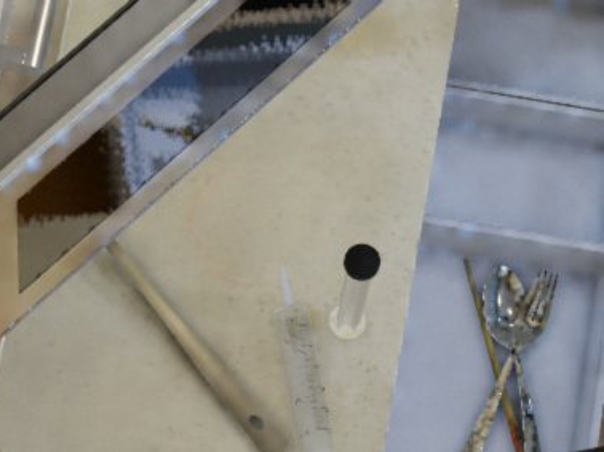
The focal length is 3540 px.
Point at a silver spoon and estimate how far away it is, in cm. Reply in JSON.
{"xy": [505, 294], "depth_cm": 301.1}
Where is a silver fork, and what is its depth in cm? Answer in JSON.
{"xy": [523, 326], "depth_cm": 299.9}
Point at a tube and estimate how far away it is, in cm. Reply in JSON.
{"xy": [358, 269], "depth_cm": 269.5}
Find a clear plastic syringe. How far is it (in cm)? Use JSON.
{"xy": [313, 451], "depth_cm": 277.4}
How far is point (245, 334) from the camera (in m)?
2.83
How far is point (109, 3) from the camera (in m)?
2.92
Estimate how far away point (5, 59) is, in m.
1.85
